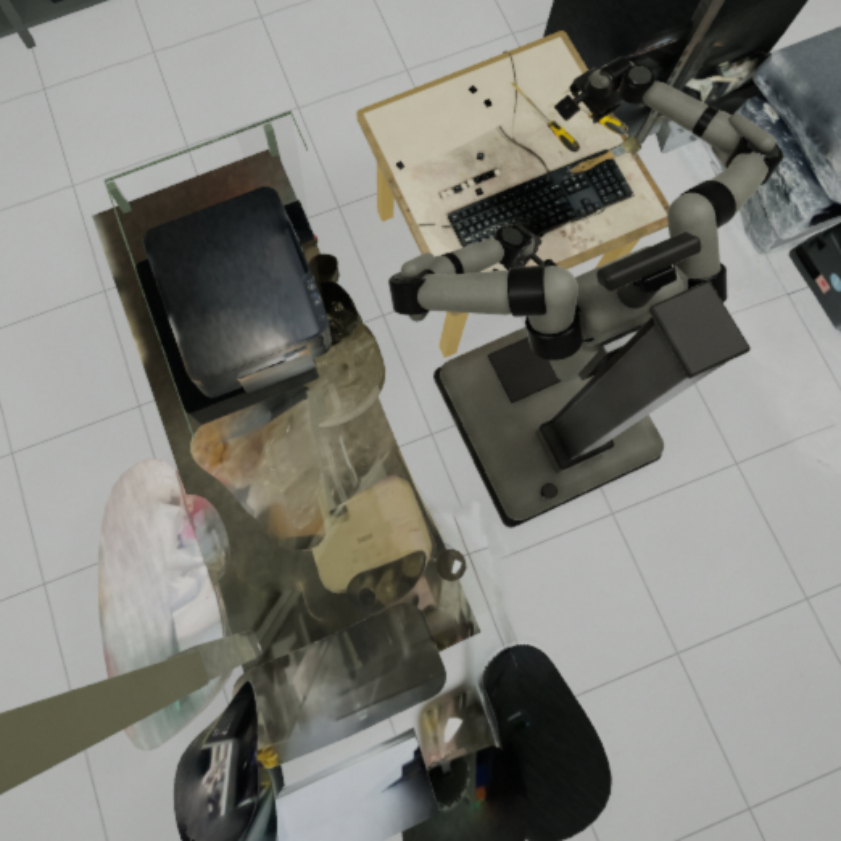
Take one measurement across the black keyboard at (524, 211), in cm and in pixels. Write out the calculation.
Real size ≈ 43.7 cm
Endpoints: (457, 239), (621, 172)
Apparent size = sqrt((621 - 457)^2 + (239 - 172)^2) = 177 px
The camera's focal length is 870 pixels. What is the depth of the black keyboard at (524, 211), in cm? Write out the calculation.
Depth = focal length * real size / apparent size = 870 * 43.7 / 177 = 214.8 cm
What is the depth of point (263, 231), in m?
2.04
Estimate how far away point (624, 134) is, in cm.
215.6
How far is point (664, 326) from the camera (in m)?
1.37
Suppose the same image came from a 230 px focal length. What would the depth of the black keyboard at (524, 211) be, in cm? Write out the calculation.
Depth = focal length * real size / apparent size = 230 * 43.7 / 177 = 56.8 cm
